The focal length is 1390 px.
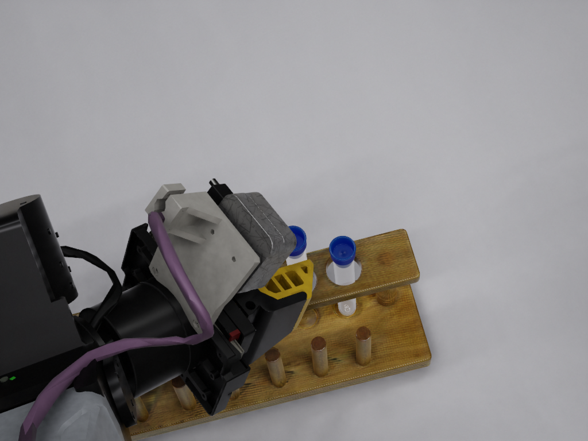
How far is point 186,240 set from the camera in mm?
749

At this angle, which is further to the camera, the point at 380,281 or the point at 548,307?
the point at 548,307

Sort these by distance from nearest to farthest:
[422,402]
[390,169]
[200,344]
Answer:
[200,344] < [422,402] < [390,169]

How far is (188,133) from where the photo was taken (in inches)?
39.97

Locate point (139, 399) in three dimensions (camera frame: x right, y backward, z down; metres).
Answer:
(-0.098, -0.879, 0.113)

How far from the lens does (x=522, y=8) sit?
1.039 meters

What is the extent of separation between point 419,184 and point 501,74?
10.7cm

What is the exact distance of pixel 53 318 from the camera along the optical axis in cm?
70.6

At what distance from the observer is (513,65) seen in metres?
1.021

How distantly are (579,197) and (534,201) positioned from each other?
0.102 ft

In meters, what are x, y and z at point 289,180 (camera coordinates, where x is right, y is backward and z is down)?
(-0.004, -0.996, -0.029)

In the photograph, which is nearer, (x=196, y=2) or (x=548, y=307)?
(x=548, y=307)

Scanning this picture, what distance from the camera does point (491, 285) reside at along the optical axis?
955mm

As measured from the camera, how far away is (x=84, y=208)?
996 mm

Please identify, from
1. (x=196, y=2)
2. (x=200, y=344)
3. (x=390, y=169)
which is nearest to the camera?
(x=200, y=344)

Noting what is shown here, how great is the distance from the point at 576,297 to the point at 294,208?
0.675 ft

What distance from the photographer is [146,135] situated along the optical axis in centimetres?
101.6

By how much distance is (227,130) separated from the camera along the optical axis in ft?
3.329

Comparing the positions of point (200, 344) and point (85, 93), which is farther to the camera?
point (85, 93)

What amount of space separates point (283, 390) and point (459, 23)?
31.5cm

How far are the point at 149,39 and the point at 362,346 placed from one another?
1.032 feet

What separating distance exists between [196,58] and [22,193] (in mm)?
164

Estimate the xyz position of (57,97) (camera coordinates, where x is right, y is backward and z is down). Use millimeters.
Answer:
(-176, -1033, -91)
